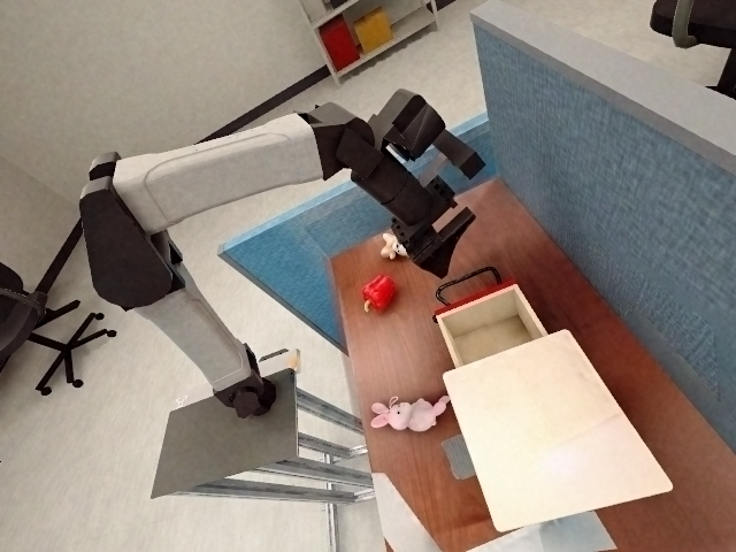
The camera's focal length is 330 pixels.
Q1. From the viewpoint of this shot, is the red bell pepper located at (x=381, y=286) under 140 cm away? Reply YES or NO.
A1. YES

Q2. depth of the beige box located at (x=572, y=466)
Give it in centimeters.
A2. 30.2

Q3. How far back from the lens is the drawer located at (x=508, y=308) (centimeters)?
A3. 47.6

Q4. What distance separates the pink rabbit located at (x=400, y=414) from the camera (centimeters)?
A4. 46.8

Q5. Distance of pixel (x=237, y=252) from the lens (centimeters)?
A5. 76.0

Q6. Along the viewing direction, how far away is pixel (x=342, y=202) (centimeters)?
A6. 70.0

Q7. How far is pixel (x=319, y=529) from me, looking through this camera (centimeters)?
A7. 114.3

